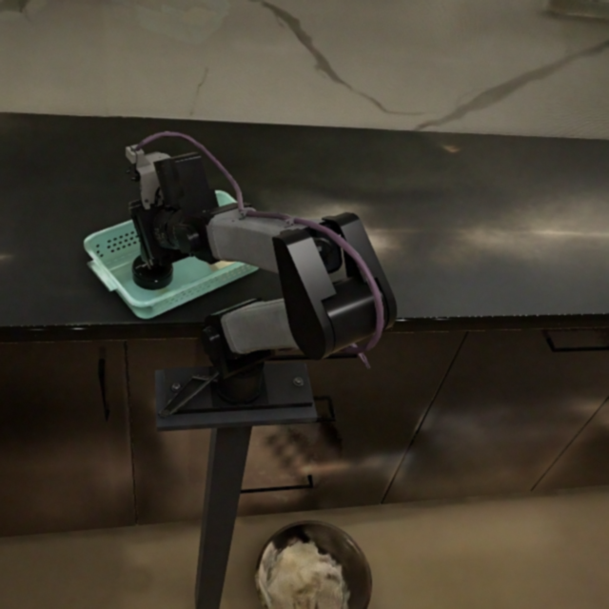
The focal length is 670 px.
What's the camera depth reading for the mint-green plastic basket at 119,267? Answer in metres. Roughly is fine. Around 1.10 metres.
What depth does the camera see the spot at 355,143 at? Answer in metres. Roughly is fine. Around 1.47 metres.
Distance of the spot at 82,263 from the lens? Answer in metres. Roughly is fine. Around 1.10 metres.
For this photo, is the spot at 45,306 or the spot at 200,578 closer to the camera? The spot at 45,306.
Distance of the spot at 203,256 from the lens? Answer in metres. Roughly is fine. Around 0.83 metres.
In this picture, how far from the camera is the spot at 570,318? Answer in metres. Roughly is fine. Around 1.20 metres.
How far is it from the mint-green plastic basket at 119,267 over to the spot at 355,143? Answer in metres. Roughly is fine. Around 0.63 metres.
